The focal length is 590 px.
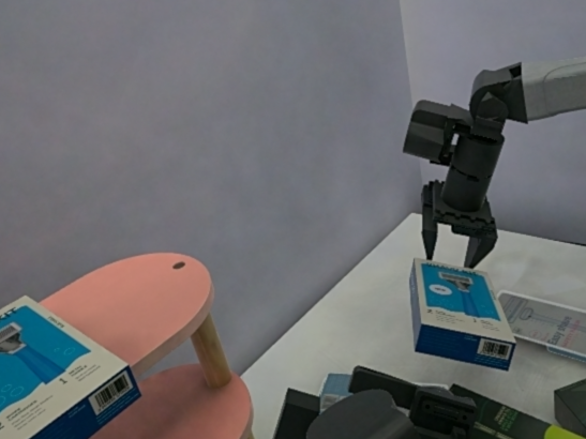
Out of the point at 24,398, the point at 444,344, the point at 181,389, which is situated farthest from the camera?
the point at 181,389

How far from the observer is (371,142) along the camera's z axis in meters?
1.188

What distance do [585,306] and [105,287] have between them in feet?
2.502

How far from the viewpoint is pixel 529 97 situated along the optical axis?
0.662 m

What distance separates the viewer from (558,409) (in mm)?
786

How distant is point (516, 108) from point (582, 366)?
434 millimetres

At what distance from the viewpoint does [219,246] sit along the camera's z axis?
939 mm

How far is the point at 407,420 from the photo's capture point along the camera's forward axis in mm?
339

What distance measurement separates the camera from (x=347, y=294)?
1.148 meters

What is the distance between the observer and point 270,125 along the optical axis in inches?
38.00

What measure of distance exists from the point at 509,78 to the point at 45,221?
57.1 centimetres

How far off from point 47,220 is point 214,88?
29.5 centimetres

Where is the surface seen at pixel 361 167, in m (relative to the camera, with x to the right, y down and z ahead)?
(0.139, -0.105, 1.181)

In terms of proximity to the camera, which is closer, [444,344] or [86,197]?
[444,344]

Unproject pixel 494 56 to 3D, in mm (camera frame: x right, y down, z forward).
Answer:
(384, -312, 1093)

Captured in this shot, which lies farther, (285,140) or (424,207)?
(285,140)

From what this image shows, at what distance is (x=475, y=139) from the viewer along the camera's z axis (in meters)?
0.721

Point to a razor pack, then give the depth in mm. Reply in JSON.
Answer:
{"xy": [544, 329], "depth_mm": 921}
